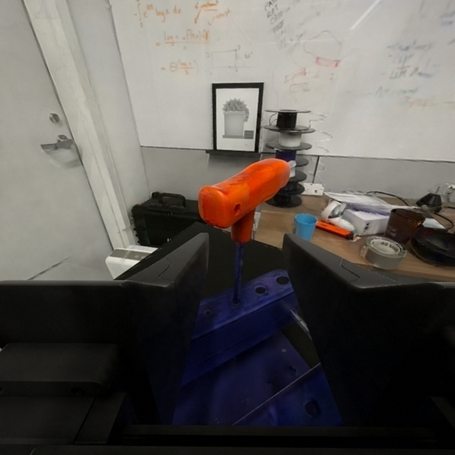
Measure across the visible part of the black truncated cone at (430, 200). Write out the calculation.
Real span: about 12.1 cm
Endpoints: (427, 212), (435, 186)
Apparent span = sqrt((435 - 427)^2 + (212 - 186)^2) = 27 px
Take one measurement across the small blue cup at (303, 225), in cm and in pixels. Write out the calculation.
Real span: about 6.9 cm
Endpoints: (295, 222), (313, 229)
Apparent span = sqrt((313 - 295)^2 + (229 - 222)^2) = 19 px
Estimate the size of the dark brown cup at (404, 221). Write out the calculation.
Real span: about 11.8 cm
Endpoints: (395, 241), (410, 210)
Apparent span = sqrt((410 - 395)^2 + (241 - 210)^2) = 34 px
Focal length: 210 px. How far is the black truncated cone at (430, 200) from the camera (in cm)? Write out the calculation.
Depth = focal length * real span / apparent span = 210 * 12.1 / 27 = 94.1 cm
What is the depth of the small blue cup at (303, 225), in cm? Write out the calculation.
Depth = focal length * real span / apparent span = 210 * 6.9 / 19 = 76.3 cm
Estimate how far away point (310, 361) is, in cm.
19.2
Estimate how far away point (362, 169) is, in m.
1.105
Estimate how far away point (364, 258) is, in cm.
68.4
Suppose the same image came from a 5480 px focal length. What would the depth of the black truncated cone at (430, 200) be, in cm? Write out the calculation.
Depth = focal length * real span / apparent span = 5480 * 12.1 / 27 = 2455.9 cm
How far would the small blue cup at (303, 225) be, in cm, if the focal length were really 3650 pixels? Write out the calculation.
Depth = focal length * real span / apparent span = 3650 * 6.9 / 19 = 1325.5 cm
